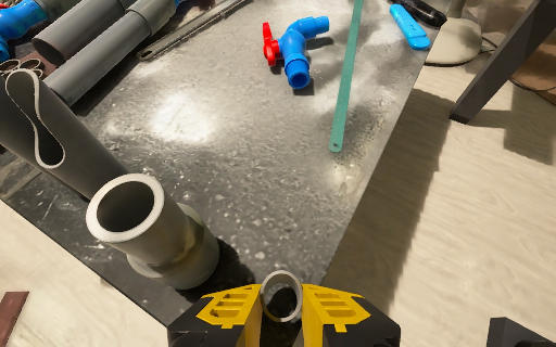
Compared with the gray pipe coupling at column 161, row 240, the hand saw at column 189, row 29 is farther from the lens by 20 centimetres.
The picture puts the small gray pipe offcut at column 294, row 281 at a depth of 13 centimetres.
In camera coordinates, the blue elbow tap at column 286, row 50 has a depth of 26 centimetres.
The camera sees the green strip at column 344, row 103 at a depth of 25 centimetres.
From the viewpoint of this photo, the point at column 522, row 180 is 52 centimetres away.
